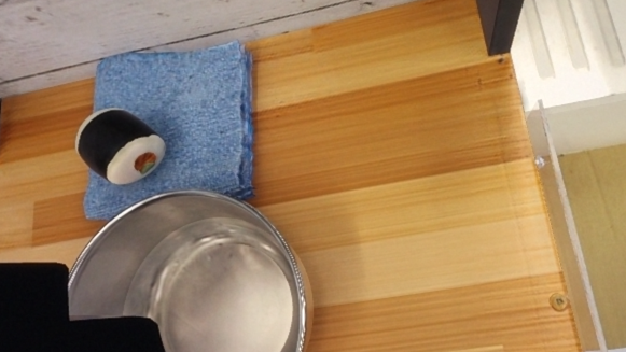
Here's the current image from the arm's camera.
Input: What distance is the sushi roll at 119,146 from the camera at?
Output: roughly 21.4 cm
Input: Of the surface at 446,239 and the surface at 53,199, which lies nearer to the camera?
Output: the surface at 446,239
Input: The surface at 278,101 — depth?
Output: roughly 24.0 cm
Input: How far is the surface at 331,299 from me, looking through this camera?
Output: roughly 20.0 cm
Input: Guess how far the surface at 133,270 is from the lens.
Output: roughly 22.0 cm
